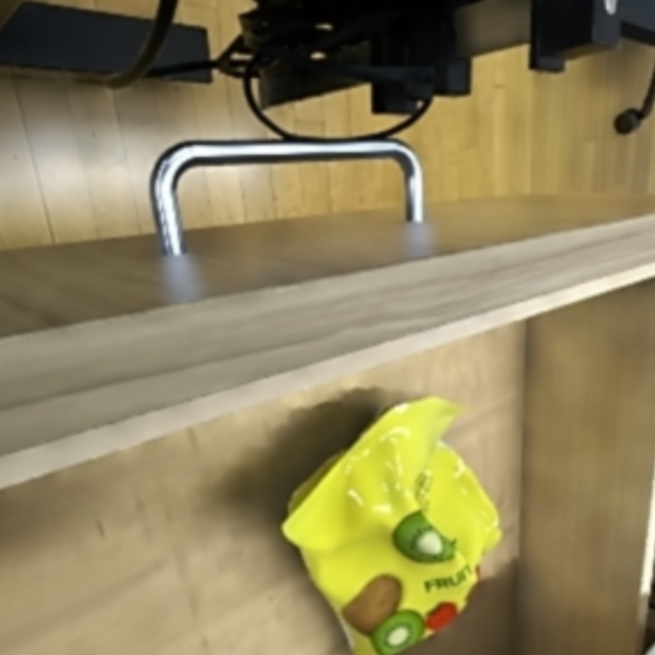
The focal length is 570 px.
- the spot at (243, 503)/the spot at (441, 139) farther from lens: The spot at (441, 139)
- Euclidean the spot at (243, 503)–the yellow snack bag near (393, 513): 6.7 cm
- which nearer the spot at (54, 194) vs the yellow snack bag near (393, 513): The yellow snack bag near (393, 513)
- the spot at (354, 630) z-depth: 26.3 cm
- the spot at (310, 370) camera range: 14.8 cm
